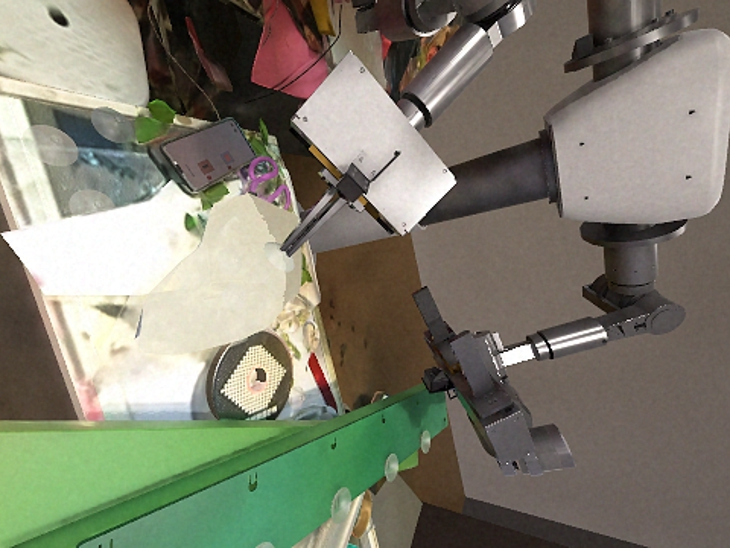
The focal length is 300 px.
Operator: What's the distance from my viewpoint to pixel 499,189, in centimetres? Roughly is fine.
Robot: about 72 cm
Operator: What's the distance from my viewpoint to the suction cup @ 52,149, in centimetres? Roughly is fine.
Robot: about 28 cm
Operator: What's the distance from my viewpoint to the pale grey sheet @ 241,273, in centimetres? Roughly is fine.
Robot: about 40 cm
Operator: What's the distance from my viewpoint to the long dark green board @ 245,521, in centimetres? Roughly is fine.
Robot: about 32 cm
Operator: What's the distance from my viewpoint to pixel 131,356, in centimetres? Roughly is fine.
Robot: about 32 cm
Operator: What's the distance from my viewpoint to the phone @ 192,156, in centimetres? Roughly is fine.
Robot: about 41 cm
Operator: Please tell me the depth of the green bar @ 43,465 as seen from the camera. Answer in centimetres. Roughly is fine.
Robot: about 23 cm
